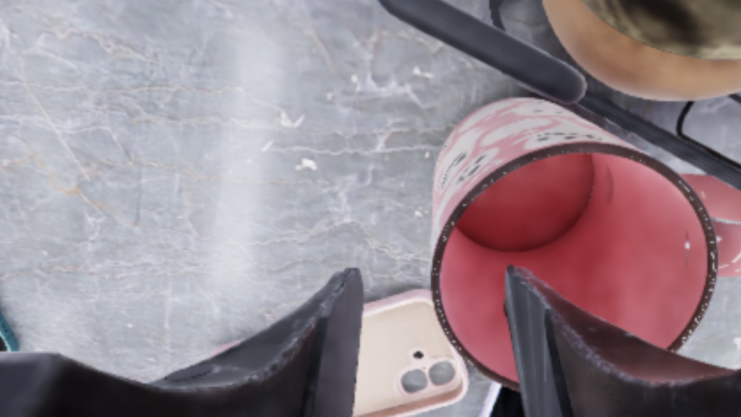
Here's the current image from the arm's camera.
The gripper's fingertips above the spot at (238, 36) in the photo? Nope
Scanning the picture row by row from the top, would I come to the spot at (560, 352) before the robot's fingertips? Nope
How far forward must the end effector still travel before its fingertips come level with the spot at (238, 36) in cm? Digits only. 14.6
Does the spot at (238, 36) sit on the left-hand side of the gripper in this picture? Yep
